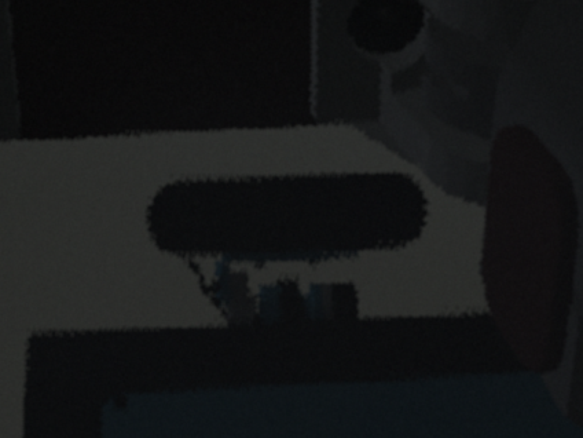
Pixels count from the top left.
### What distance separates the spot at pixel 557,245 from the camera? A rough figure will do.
5 inches.

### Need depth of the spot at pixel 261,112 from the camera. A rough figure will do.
5 inches.

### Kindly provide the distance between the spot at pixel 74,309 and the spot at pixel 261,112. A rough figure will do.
1 inch.

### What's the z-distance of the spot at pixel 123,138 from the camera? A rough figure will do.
5 inches.

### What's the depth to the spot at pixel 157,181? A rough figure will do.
5 inches.

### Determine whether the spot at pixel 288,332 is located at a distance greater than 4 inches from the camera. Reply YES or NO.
YES.

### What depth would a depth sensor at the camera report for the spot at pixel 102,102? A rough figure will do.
5 inches.

